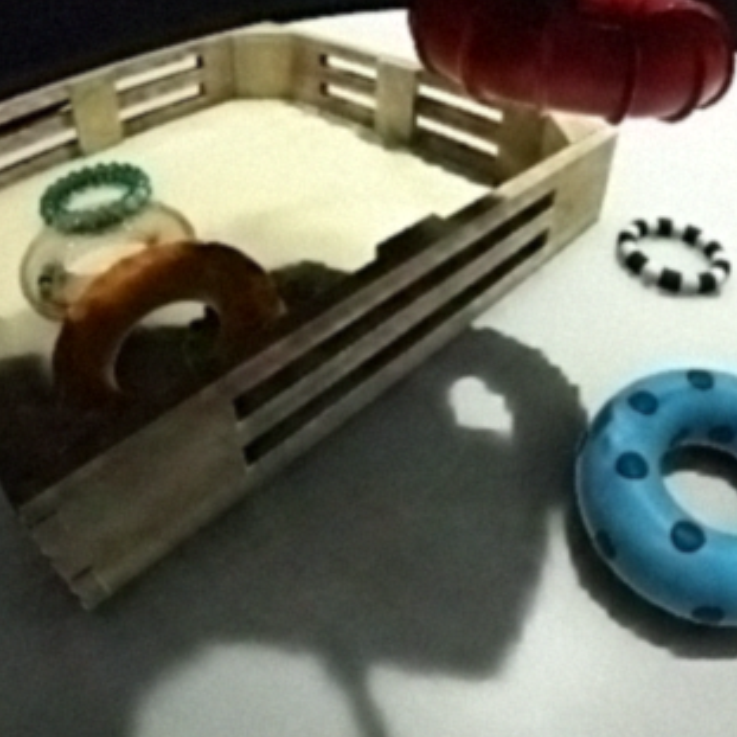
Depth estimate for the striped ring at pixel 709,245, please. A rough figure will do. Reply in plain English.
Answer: I'd estimate 0.30 meters.
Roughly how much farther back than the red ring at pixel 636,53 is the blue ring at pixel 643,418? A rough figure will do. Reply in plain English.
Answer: Roughly 0.07 meters.
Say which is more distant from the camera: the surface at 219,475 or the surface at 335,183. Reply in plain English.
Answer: That's the surface at 335,183.
